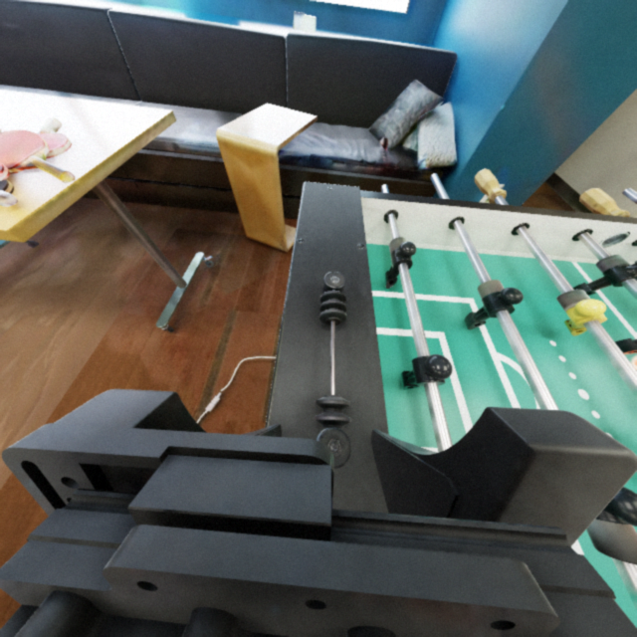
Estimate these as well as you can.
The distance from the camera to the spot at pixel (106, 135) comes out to 62.4 cm.
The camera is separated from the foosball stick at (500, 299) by 30.7 cm.
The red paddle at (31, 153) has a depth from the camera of 49.6 cm.
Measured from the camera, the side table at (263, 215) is 129.4 cm away.
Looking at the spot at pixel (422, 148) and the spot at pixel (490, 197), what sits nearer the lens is the spot at pixel (490, 197).
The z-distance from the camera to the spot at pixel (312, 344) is 22.2 cm.
